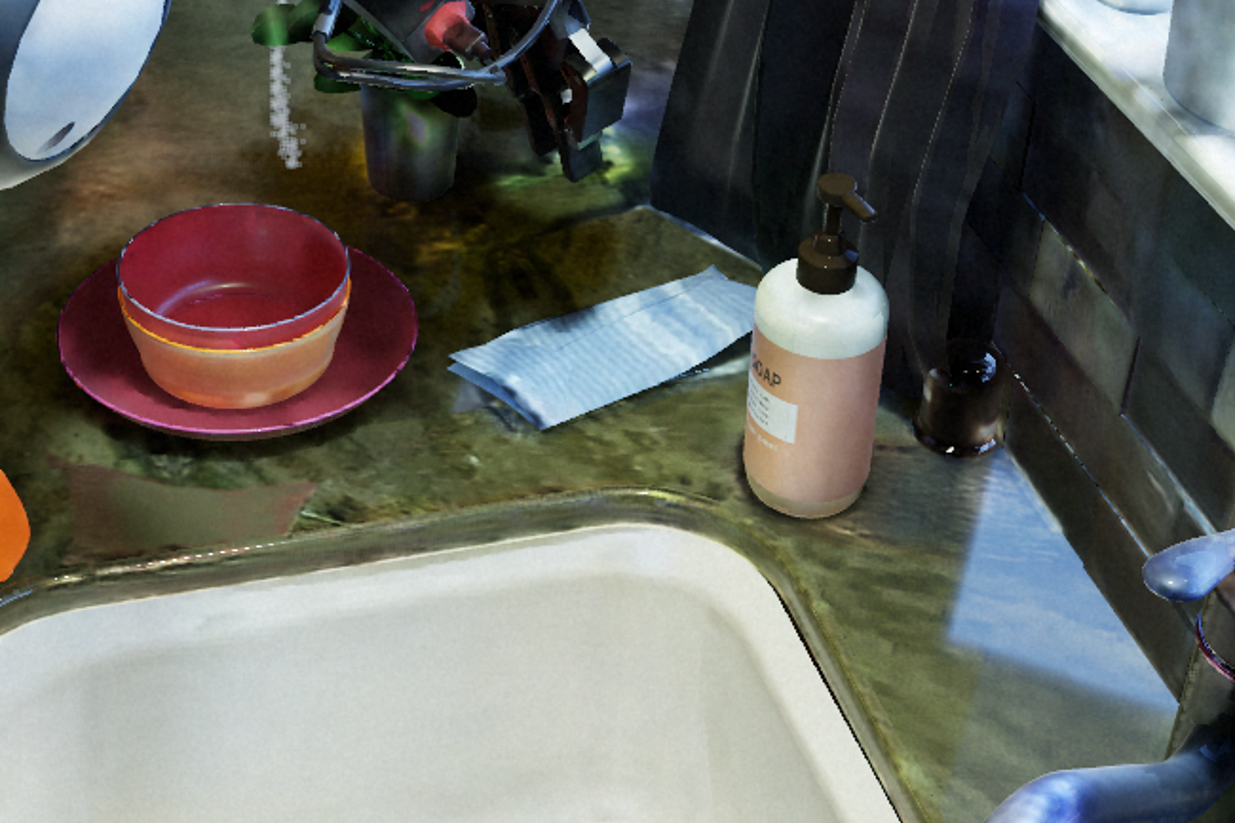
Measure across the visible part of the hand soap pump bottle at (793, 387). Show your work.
Actual size ≈ 6.4 cm
Opposite edges: (748, 382), (877, 397)
Size in pixels = √((877 − 748)² + (397 − 382)²) = 130 px
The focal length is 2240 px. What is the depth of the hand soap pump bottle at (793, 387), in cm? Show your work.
Distance from the camera = focal length × actual size / size in pixels = 2240 × 6.4 / 130 = 110.3 cm
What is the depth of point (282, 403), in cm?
117.4
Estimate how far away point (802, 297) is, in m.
1.077
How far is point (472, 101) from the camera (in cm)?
127.6
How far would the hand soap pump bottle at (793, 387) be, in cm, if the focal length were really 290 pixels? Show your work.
Distance from the camera = focal length × actual size / size in pixels = 290 × 6.4 / 130 = 14.3 cm
